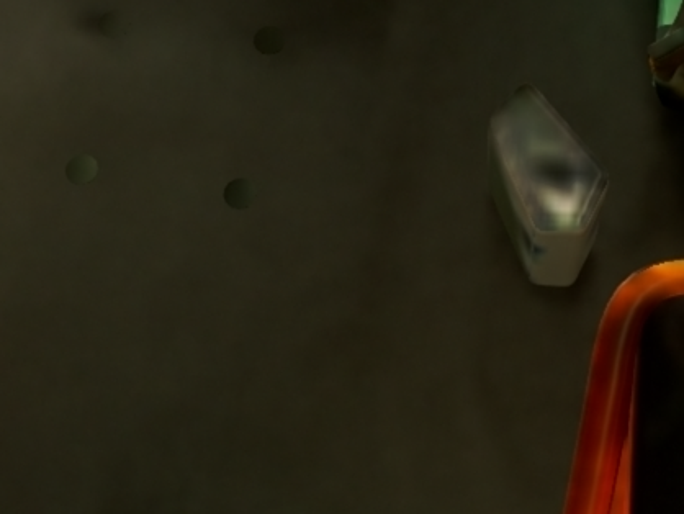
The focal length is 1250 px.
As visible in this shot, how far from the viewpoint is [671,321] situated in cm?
15.1

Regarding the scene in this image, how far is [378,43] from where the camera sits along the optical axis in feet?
0.654

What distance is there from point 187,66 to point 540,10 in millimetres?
57

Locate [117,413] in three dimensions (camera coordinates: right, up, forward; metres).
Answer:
(-0.033, -0.023, 0.182)

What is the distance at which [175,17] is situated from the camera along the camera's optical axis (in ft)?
0.671

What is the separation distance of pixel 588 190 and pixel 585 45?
40 mm

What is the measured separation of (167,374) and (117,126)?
4.2 centimetres

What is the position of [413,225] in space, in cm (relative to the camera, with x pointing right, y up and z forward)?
(1.1, 0.5, 18.8)

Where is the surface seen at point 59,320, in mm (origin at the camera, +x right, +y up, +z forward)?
(-42, -9, 188)

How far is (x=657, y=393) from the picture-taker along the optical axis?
14.6 cm

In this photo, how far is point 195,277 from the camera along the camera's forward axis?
188 millimetres

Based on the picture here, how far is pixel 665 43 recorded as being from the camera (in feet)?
0.478

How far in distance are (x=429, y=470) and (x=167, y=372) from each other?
0.041m

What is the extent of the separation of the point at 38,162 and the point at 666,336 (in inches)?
4.01

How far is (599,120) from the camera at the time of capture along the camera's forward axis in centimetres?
19.1

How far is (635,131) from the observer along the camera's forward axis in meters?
0.190

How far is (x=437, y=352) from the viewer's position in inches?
7.10

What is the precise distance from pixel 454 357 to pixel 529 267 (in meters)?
0.017
